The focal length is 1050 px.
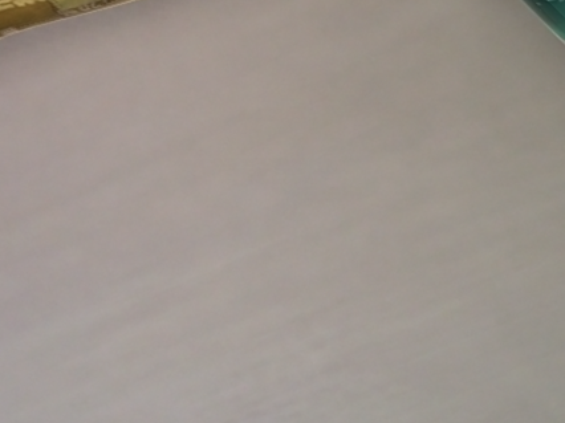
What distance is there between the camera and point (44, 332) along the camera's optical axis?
38.2 centimetres

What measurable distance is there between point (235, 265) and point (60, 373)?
0.268 ft

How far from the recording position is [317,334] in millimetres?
380

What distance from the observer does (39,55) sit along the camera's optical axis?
1.069 feet

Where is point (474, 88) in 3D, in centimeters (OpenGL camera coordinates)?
(6.0, 3.9, -32.9)

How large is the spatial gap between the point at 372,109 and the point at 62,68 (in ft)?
0.32

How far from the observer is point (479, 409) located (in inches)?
15.62

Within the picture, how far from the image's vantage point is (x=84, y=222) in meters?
0.36

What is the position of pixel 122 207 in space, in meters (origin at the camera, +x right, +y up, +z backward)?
(-0.054, 0.001, -0.354)

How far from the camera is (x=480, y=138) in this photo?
338mm

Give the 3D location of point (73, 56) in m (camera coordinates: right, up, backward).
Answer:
(-0.065, 0.048, -0.326)

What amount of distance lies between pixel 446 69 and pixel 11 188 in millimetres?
148

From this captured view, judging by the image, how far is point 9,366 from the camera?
0.39 meters

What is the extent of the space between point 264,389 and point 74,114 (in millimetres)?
128

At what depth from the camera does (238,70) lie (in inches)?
12.88

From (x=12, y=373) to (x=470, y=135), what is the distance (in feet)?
0.62

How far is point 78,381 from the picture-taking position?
393 mm
